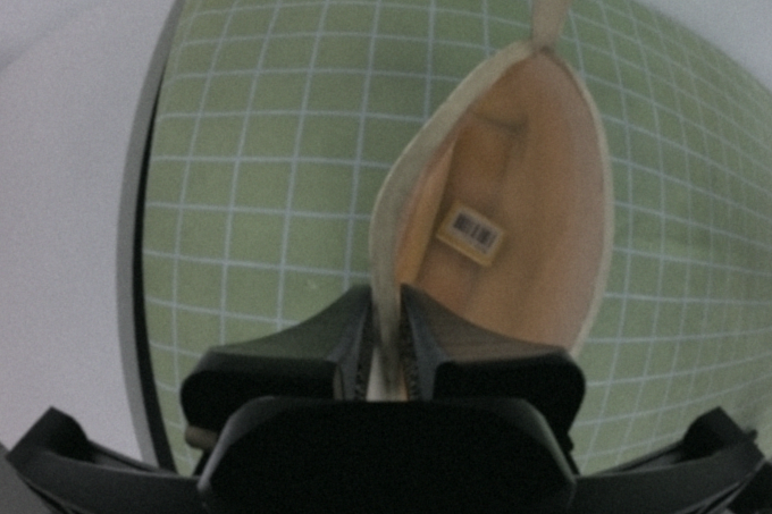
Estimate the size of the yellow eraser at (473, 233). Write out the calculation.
Actual size ≈ 3.3 cm
Edges: (445, 217), (498, 249)
Size in pixels = √((498 - 445)² + (249 - 217)²) = 62 px
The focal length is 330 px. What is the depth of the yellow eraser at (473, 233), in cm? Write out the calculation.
Distance = focal length · actual size / size in pixels = 330 · 3.3 / 62 = 17.6 cm
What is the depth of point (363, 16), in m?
0.229
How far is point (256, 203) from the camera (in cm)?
23.0
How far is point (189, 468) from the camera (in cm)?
23.0
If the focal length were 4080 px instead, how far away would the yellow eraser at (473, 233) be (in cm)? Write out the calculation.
Distance = focal length · actual size / size in pixels = 4080 · 3.3 / 62 = 217.2 cm
